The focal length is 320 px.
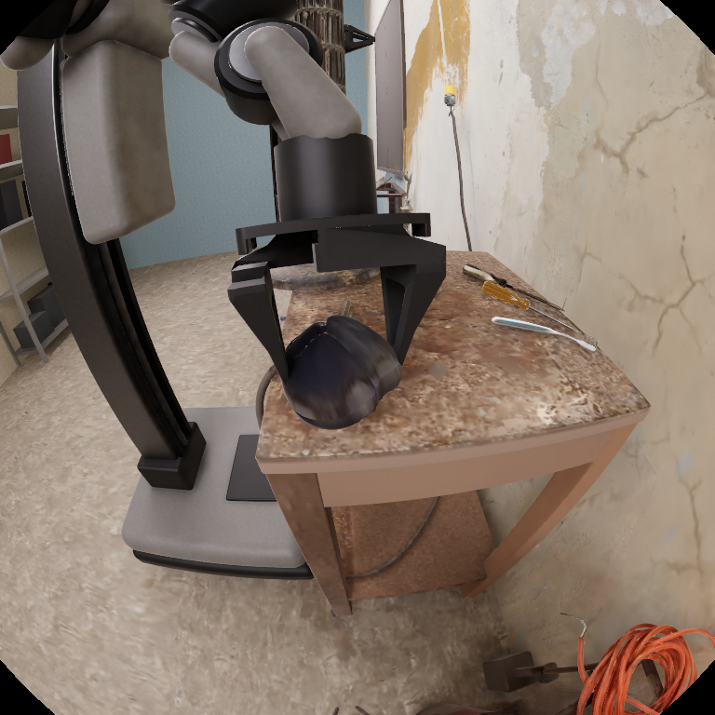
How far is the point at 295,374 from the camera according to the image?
194mm

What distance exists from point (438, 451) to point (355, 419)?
0.07 meters

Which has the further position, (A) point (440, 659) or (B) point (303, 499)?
(A) point (440, 659)

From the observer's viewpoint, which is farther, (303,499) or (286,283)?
(286,283)

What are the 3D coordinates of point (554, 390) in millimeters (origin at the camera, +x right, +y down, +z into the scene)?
(169, 28, 241)

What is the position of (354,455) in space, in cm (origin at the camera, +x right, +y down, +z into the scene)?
(-0.2, 6.3, 20.0)

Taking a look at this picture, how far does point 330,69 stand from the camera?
30.4 cm

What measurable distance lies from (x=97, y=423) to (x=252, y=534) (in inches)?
41.60

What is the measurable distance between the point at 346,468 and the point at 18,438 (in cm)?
187.9

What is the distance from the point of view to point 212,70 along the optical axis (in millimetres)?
113

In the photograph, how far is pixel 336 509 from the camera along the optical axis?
24.98 inches

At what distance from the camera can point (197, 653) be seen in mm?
467

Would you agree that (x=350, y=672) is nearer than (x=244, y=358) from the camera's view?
Yes

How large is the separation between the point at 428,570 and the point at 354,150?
647mm

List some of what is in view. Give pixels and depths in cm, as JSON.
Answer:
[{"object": "dark cable", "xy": [448, 100], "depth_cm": 55.8}, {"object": "orange cable coil", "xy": [582, 641], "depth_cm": 14.0}, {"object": "white slender utensil", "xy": [523, 325], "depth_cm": 31.6}, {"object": "orange handled screwdriver", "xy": [496, 292], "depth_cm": 37.2}]

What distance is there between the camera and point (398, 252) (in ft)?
0.53

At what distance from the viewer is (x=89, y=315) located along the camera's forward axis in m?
0.40

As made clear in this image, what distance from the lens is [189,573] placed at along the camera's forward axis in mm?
643
